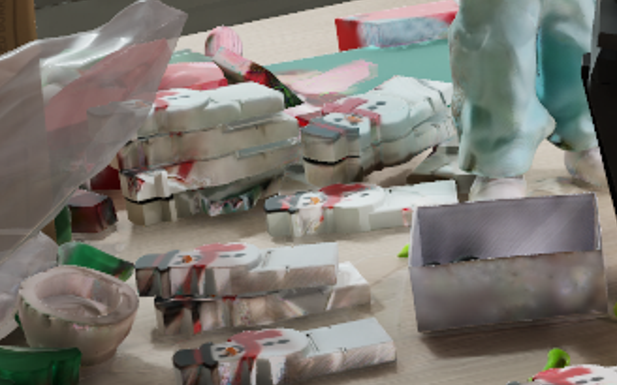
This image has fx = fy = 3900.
From the viewpoint of this shot, is point 253,357 under 3 meters away? (Y/N)
Answer: Y
What distance is point 132,365 from the camera at?
Answer: roughly 1.48 meters
From where this photo was taken, how far away is point 236,275?
Answer: roughly 1.49 meters
Where along the depth axis is point 441,166, counting from the camera?
Answer: roughly 1.63 meters
